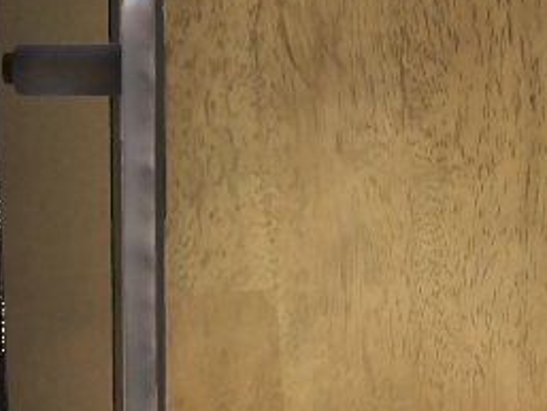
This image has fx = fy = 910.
The camera sees the surface at [450, 37] at a depth of 0.415 metres.
Measured from the camera, the surface at [228, 96] is 0.405 metres away.
The surface at [533, 192] is at a depth of 0.435 metres.
The surface at [373, 388] has a depth from the camera of 0.444 metres.
The distance separating the surface at [220, 341] and the surface at [533, 192] is roughly 0.156 metres.
The depth of the surface at [179, 284] is 0.419 metres.
The distance between the lens and the surface at [352, 405] is 0.444 metres.
